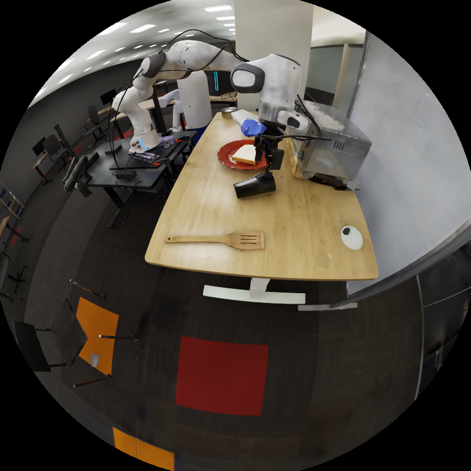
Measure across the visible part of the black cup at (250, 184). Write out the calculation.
Real size ≈ 13.2 cm
Opposite edges: (234, 188), (274, 180)
Size in the image = √((274 - 234)² + (188 - 180)²) = 41 px
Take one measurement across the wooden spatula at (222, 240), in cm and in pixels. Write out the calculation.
Real size ≈ 29.8 cm
Opposite edges: (164, 240), (263, 240)
Size in the image = 263 - 164 = 99 px
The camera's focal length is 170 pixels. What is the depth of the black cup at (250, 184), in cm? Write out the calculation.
Distance from the camera = focal length × real size / size in the image = 170 × 13.2 / 41 = 54.7 cm
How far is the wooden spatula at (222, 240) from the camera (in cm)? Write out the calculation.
Distance from the camera = focal length × real size / size in the image = 170 × 29.8 / 99 = 51.2 cm
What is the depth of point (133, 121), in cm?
63.4
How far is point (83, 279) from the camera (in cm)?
120.3
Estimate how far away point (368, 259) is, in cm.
41.8
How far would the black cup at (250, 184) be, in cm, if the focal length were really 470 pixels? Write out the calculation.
Distance from the camera = focal length × real size / size in the image = 470 × 13.2 / 41 = 151.3 cm
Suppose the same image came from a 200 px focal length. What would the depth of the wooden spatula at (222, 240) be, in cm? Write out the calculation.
Distance from the camera = focal length × real size / size in the image = 200 × 29.8 / 99 = 60.2 cm
